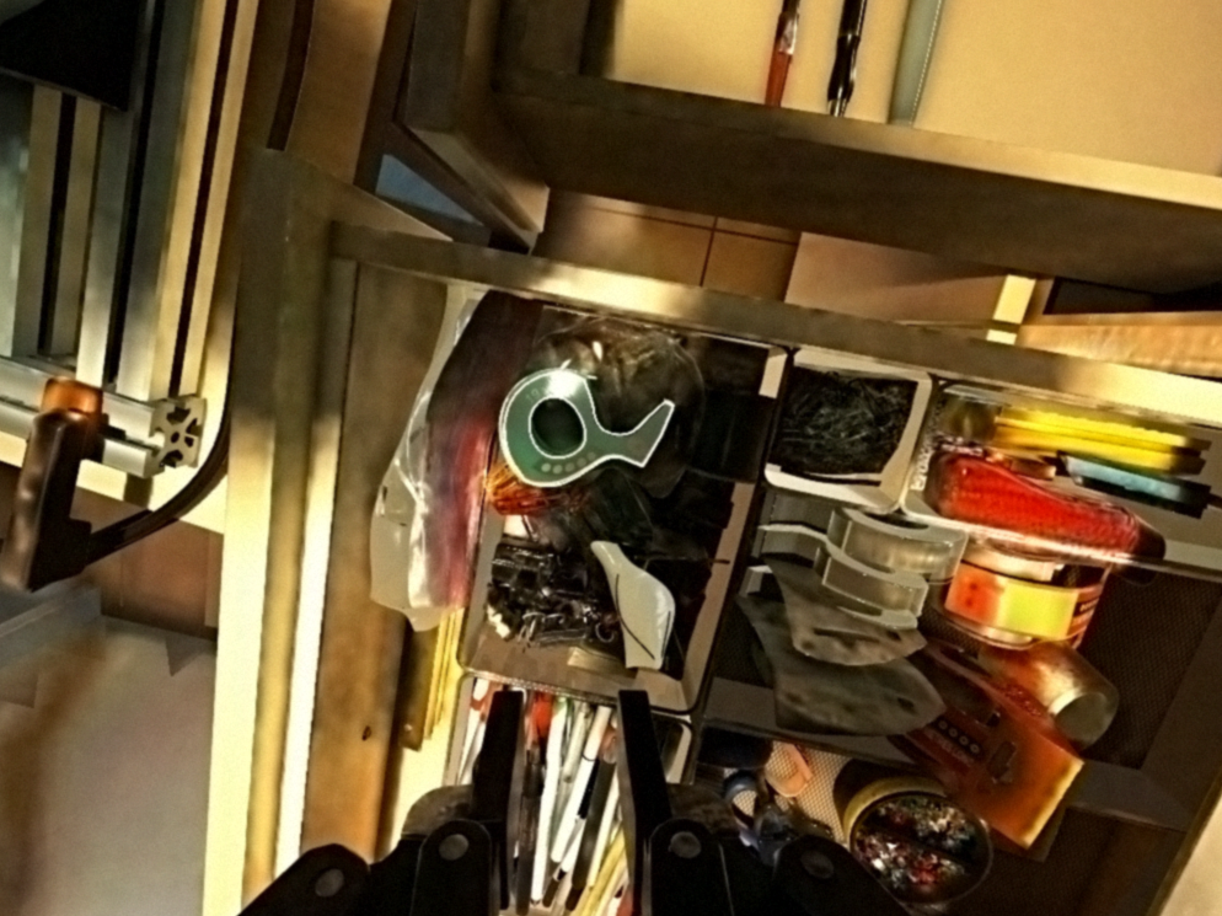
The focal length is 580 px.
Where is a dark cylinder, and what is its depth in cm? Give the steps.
Position in the image: (727, 438)
Edges: (720, 479), (740, 389)
Size in the image = √((740 − 720)² + (479 − 389)²) = 92 px
True size ≈ 4.8 cm
Depth = focal length × true size ÷ size in the image = 580 × 4.8 ÷ 92 = 30.3 cm
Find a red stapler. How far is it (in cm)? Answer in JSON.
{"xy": [996, 492], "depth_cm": 30.6}
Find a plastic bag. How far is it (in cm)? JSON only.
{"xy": [466, 411], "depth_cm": 31.1}
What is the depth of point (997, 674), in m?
0.35
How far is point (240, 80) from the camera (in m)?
0.30
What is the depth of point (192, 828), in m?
0.87
